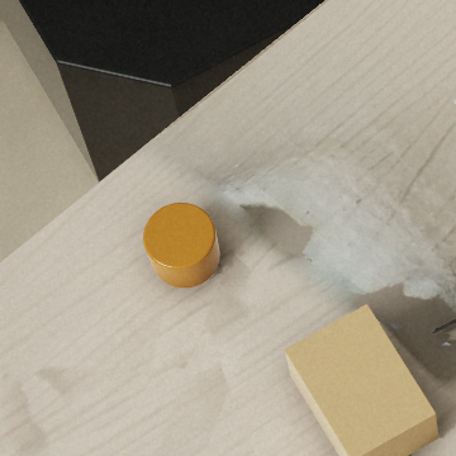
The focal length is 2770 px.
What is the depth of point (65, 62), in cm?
199.2
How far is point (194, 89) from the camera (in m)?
1.999
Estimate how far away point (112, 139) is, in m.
2.094
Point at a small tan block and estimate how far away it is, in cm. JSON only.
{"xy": [365, 405], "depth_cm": 130.8}
